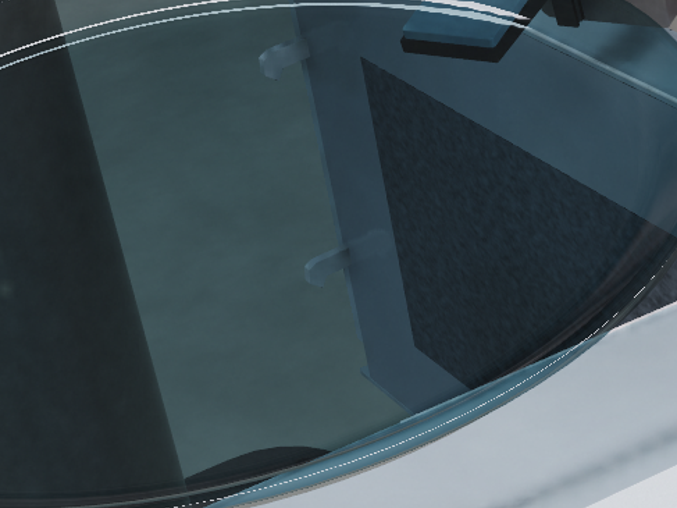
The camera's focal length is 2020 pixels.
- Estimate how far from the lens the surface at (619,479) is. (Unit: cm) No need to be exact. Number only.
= 47
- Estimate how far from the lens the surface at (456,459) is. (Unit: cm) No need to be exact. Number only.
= 48
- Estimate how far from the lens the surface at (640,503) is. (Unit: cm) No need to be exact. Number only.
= 46
